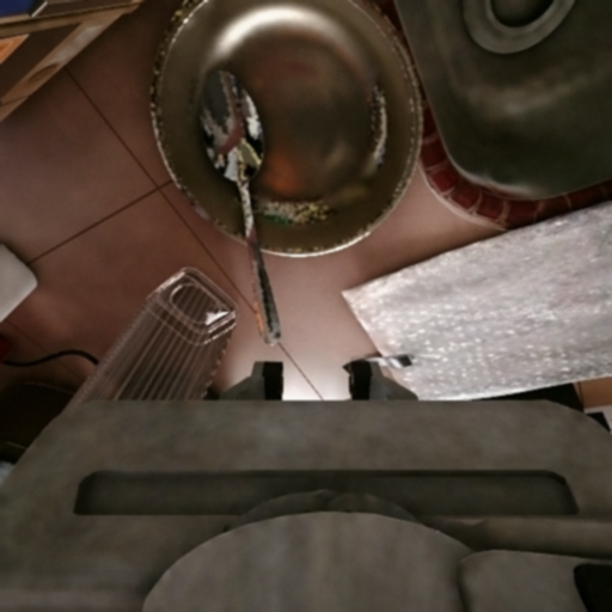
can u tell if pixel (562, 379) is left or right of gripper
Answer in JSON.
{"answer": "right"}
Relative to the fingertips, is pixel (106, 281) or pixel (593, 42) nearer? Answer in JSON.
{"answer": "pixel (106, 281)"}
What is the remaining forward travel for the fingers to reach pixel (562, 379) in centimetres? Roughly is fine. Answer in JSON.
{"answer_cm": 13}
